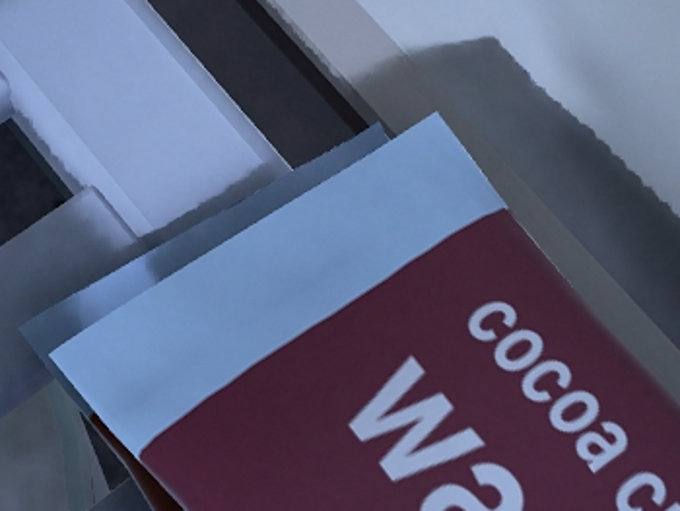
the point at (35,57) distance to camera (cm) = 24.5
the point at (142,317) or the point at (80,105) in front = point at (142,317)
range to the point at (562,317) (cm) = 18.1
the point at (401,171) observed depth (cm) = 19.9
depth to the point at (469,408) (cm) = 17.5
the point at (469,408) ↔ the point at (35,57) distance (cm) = 10.9
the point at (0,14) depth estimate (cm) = 24.8
